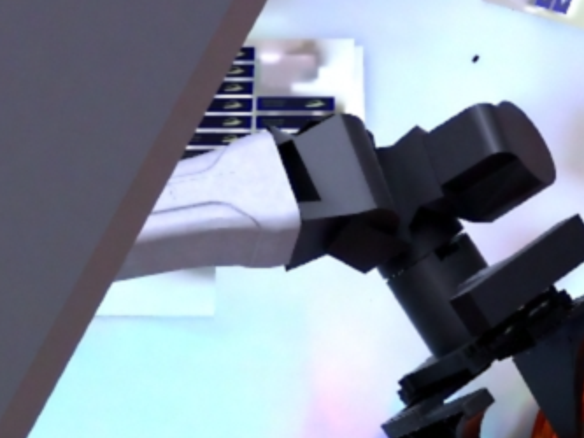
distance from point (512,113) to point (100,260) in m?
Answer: 0.82 meters
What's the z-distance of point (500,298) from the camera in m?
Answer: 2.21 meters
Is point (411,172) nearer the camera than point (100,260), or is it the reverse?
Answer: Point (100,260)
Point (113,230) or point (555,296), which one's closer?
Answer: Point (113,230)
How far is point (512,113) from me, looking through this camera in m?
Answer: 2.28 meters
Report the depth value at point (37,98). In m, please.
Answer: 1.50 meters
